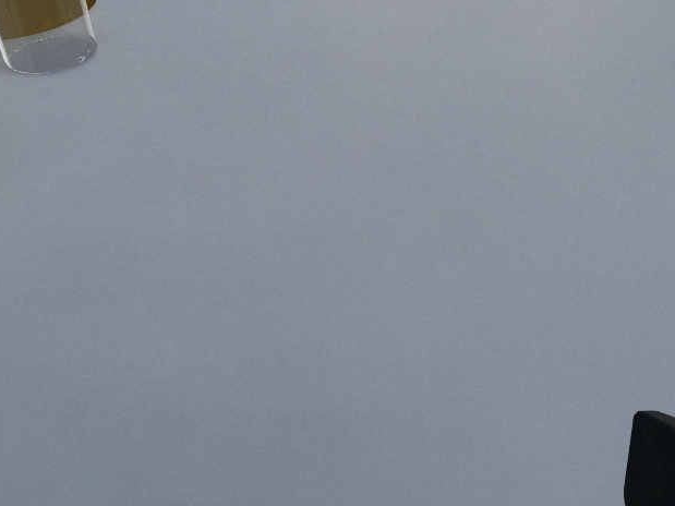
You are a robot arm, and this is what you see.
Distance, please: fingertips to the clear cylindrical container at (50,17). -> 440 millimeters
